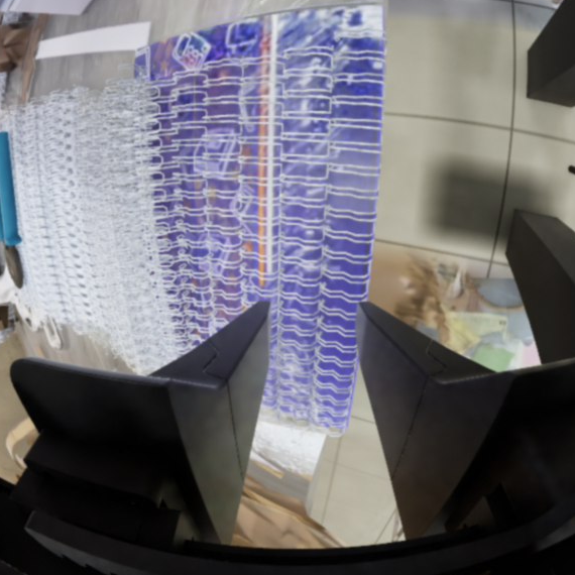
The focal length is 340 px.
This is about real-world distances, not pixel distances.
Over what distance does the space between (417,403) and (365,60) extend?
11.2 centimetres

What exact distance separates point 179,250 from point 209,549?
0.531 ft

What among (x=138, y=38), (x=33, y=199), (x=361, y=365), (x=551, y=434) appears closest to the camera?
(x=551, y=434)

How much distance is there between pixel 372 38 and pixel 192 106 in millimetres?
90

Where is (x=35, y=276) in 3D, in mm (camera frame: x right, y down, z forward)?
(-226, -3, 246)

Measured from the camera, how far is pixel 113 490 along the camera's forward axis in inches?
1.45

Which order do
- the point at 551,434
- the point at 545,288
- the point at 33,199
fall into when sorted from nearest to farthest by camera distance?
1. the point at 551,434
2. the point at 33,199
3. the point at 545,288

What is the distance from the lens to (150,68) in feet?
0.47

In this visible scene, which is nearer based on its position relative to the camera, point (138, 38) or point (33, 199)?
point (138, 38)

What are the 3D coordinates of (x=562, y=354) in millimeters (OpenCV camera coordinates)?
(358, 100, 335)

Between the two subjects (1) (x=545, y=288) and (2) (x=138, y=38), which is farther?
(1) (x=545, y=288)

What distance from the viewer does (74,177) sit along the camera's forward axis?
19.5 cm

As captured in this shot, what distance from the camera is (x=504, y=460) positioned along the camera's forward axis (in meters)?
0.04

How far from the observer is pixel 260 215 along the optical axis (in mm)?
147

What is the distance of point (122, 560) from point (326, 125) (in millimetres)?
134

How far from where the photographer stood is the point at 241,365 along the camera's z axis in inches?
2.74

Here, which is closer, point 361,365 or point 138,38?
point 361,365

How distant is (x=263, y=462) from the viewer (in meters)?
0.23

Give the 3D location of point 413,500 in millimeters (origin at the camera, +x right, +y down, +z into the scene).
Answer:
(28, 49, 63)

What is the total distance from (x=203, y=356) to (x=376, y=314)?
0.168 ft

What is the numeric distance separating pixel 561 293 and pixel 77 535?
55.1 centimetres

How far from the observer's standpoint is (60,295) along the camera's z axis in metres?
0.25

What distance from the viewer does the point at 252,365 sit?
8.0cm
